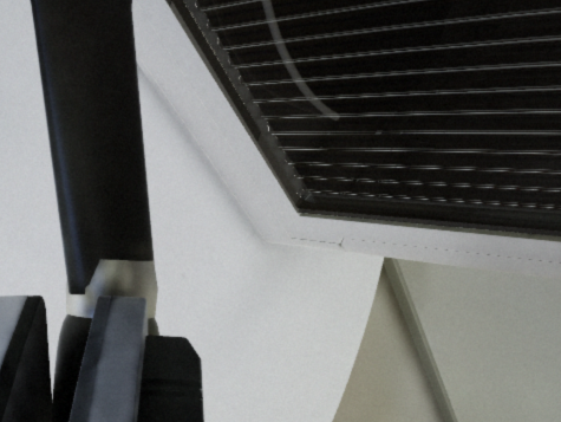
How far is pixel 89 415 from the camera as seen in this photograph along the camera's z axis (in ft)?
0.221

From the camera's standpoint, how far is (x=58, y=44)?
9.6 centimetres

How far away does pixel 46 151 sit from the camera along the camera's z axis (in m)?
0.362

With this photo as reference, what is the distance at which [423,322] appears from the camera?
102.7 cm

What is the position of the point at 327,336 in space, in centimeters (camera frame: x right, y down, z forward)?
(3.6, 9.7, 57.9)

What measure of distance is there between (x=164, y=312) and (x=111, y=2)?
34.9 centimetres

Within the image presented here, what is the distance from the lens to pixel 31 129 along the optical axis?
1.161 ft

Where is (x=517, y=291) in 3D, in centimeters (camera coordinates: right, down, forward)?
(26.4, 9.4, 89.2)

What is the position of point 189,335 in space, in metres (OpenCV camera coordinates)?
(-0.056, 0.077, 0.455)

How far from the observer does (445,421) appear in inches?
45.89

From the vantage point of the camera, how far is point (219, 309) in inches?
18.71

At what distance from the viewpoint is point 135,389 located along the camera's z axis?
0.239ft

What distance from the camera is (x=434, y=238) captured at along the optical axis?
0.408 meters

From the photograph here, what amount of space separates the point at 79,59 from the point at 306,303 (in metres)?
0.465
